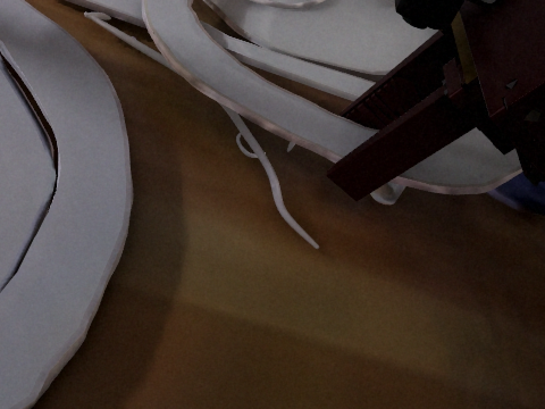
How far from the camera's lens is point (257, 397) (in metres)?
0.222

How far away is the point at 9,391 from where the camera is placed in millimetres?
178

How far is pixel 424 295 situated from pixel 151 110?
0.547ft

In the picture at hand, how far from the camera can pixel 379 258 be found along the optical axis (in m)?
0.307

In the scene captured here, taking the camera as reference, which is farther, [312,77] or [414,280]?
[312,77]

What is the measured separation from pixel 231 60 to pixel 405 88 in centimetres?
9.3

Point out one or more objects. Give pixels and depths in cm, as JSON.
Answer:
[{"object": "white disc", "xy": [64, 86], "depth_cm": 27.5}, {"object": "white ring", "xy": [301, 116], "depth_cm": 30.6}, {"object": "long thin strip", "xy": [237, 122], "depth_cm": 32.0}]

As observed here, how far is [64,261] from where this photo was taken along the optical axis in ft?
0.705

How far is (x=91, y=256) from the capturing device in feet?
0.726

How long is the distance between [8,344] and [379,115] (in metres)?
0.208

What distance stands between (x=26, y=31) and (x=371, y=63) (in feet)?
0.711

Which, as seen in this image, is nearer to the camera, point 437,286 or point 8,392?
point 8,392

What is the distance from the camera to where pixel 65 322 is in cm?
20.0

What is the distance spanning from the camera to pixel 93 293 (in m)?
0.211

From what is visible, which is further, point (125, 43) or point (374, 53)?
point (374, 53)

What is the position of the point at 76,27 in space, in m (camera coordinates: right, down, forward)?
(-0.107, -0.096, 0.329)

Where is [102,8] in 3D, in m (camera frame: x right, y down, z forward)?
(-0.094, -0.109, 0.336)

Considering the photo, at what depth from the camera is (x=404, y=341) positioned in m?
0.275
